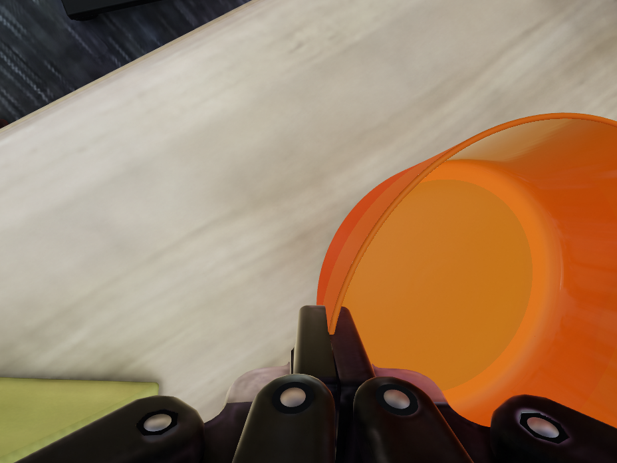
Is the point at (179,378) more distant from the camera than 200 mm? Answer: no
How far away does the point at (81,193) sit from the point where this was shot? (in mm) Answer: From where the picture was taken, the point at (81,193) is about 111 mm away.
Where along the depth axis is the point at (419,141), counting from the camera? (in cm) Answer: The point at (419,141) appears at a camera distance of 13.7 cm.
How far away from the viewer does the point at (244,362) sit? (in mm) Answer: The distance between the lens and the point at (244,362) is 134 mm.
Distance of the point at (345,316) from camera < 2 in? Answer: no
